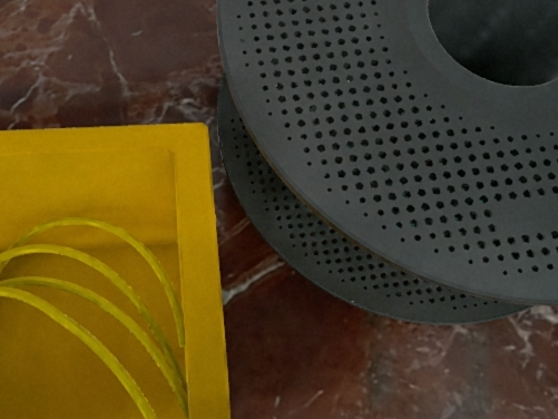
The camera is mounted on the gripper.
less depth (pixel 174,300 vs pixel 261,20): Pixel 174,300
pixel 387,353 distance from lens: 7.5 in
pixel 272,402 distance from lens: 6.9 in
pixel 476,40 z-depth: 8.6 in
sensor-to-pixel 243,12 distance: 6.2 in
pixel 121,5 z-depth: 9.2 in
